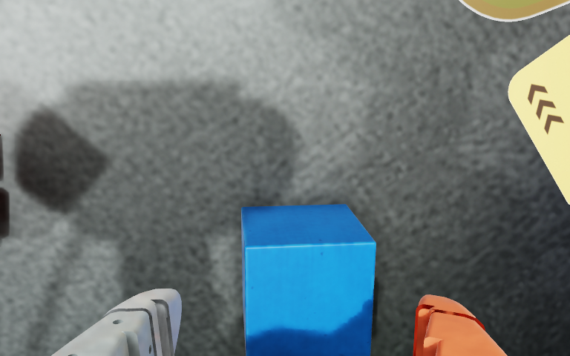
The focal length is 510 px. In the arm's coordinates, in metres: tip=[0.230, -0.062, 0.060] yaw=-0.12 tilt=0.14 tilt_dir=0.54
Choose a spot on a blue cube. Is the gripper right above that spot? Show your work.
Blue cube: pixel (295, 273)
Spot straight below the gripper: (246, 272)
Offset right in the picture ≈ 0.010 m
Offset up in the picture ≈ -0.001 m
Picture right, in the arm's axes = (cos(yaw), sin(yaw)) = (cos(-0.12), sin(-0.12)) = (0.993, -0.120)
Picture up, in the arm's axes = (-sin(yaw), cos(yaw)) = (0.120, 0.993)
Move = offset right · picture right + offset up · picture up = 0.010 · (0.993, -0.120) + (-0.001) · (0.120, 0.993) = (0.010, -0.002) m
Goal = tip + move = (0.230, -0.062) + (0.010, -0.002) = (0.240, -0.064) m
Distance to move = √(0.010² + (-0.002)²) = 0.010 m
Lined up (within 0.02 m)? 0.010 < 0.02, so yes
